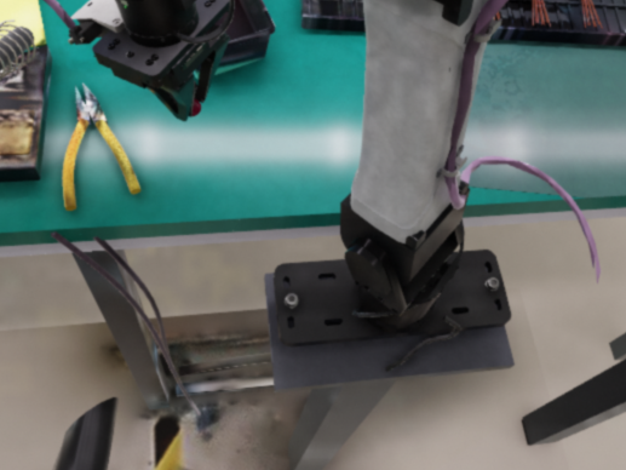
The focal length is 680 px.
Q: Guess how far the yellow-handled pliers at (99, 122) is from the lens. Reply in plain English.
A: I'd estimate 0.670 meters.
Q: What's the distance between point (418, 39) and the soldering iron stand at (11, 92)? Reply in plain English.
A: Approximately 0.491 meters.
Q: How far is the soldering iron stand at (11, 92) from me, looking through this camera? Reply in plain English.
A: Roughly 0.661 meters from the viewpoint.
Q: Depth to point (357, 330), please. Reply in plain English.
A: Depth: 0.565 meters.
